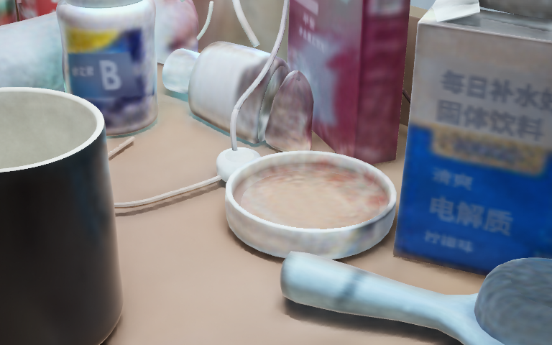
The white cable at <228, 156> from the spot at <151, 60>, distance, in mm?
about 97 mm
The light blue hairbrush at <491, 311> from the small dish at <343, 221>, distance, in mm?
about 120 mm
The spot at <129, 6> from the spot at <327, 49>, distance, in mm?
about 126 mm
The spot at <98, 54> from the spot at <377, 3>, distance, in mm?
about 178 mm
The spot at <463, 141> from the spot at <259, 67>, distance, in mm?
about 184 mm
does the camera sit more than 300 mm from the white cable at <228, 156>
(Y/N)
Y
